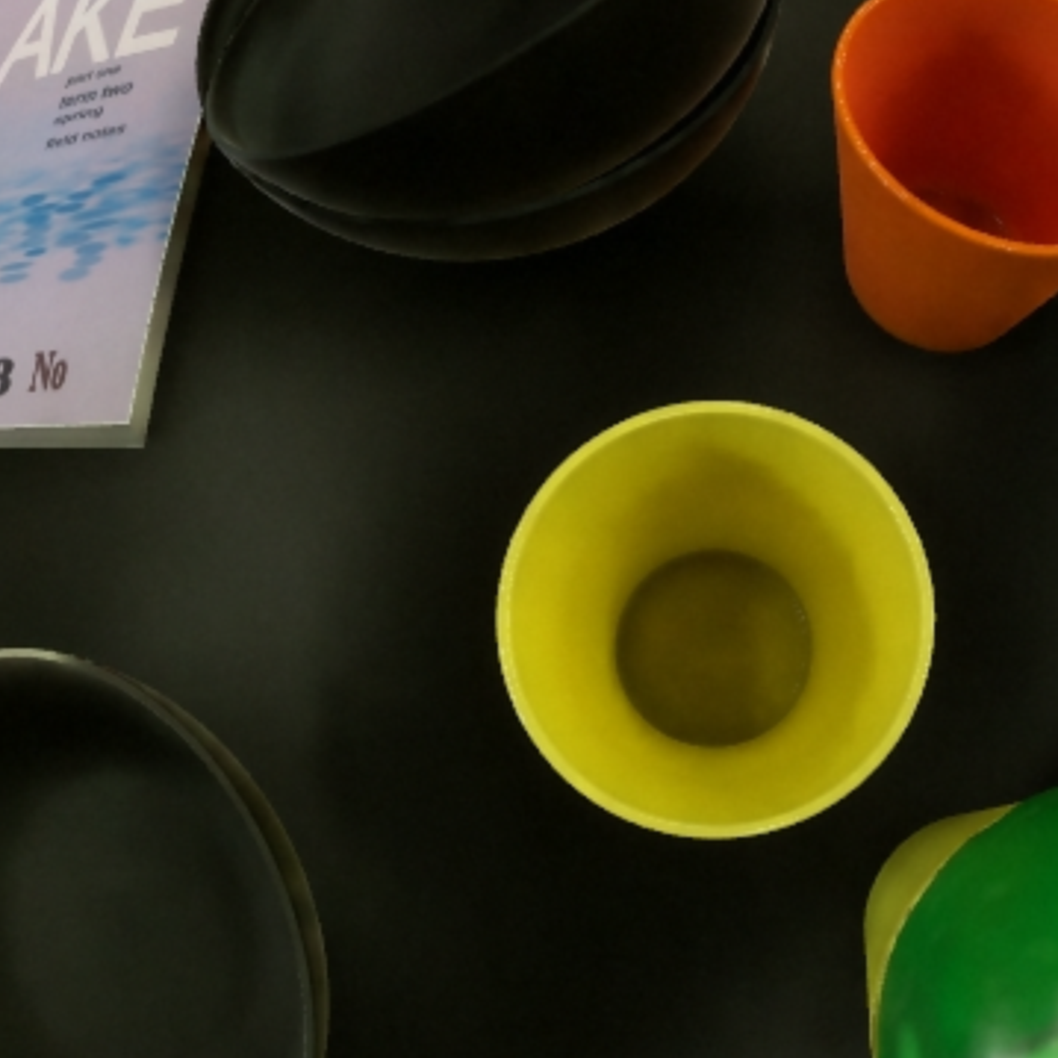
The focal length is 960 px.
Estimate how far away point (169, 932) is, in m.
0.253
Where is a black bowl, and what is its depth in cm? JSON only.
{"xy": [576, 30], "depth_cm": 16.0}
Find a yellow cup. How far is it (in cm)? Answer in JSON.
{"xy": [679, 643], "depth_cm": 24.3}
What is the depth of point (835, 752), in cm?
17.4
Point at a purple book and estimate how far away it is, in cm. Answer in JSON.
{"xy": [4, 45], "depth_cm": 31.9}
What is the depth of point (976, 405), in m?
0.244
